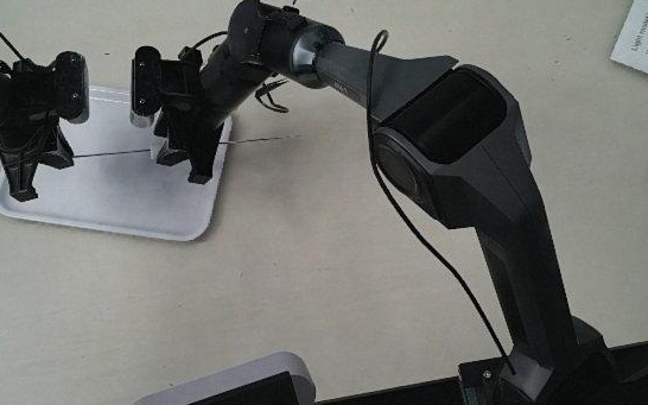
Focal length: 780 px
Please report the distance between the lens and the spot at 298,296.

89.3 cm

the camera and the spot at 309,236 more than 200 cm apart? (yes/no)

no

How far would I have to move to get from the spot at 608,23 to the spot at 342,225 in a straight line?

48.8 cm

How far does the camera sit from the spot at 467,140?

55.2 cm

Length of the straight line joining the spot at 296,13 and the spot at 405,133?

22.8 cm

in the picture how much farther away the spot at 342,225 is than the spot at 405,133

38.9 cm

